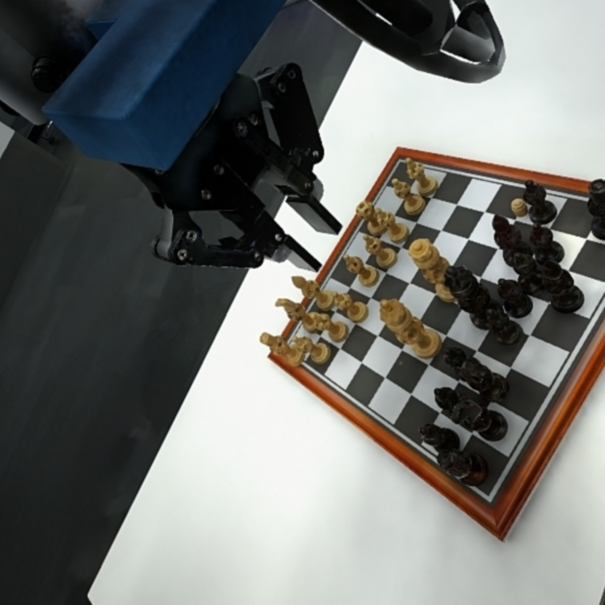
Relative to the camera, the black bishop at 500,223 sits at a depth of 47.2 centimeters.
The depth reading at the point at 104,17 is 15.8 centimeters.
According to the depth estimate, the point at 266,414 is 67.9 centimeters from the camera.
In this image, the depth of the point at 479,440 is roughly 48.7 centimeters.
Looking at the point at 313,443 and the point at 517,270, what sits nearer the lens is the point at 517,270.
